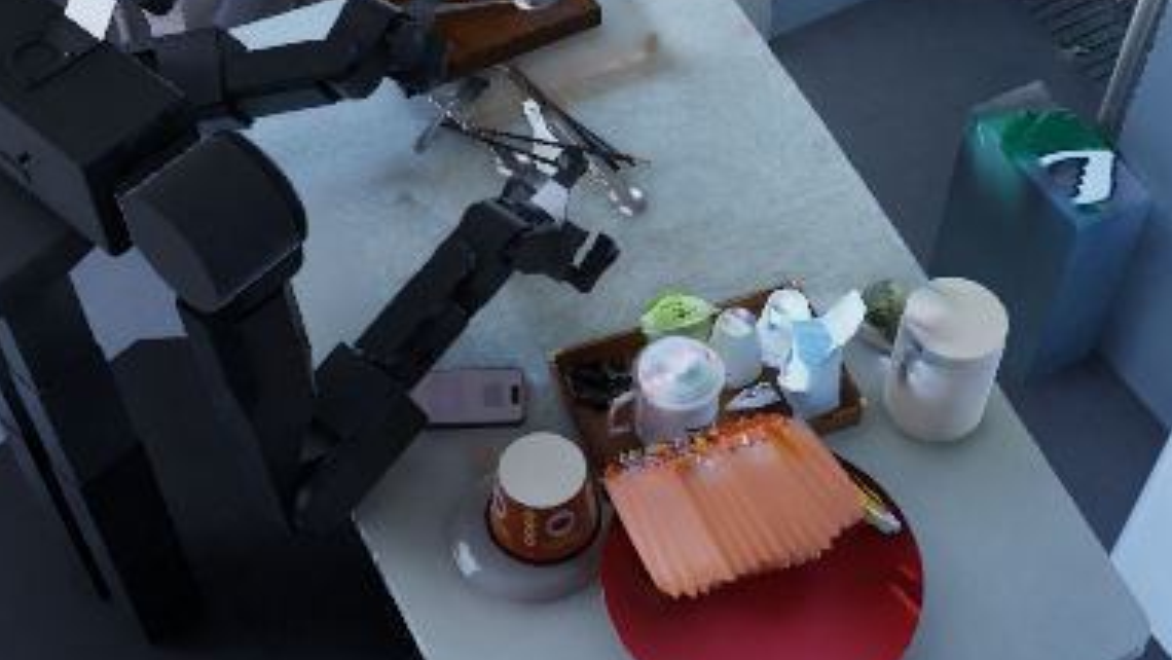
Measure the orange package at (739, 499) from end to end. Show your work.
Actual span ≈ 21.2 cm
Edge pixels: (629, 533), (842, 468)
Apparent span = √((842 − 629)² + (533 − 468)²) = 223 px
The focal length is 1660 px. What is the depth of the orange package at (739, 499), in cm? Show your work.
Depth = focal length × actual span / apparent span = 1660 × 21.2 / 223 = 157.8 cm
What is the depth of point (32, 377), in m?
1.538
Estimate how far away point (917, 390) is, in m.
1.723
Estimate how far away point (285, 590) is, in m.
2.008
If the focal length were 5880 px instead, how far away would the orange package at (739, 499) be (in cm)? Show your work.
Depth = focal length × actual span / apparent span = 5880 × 21.2 / 223 = 559.0 cm
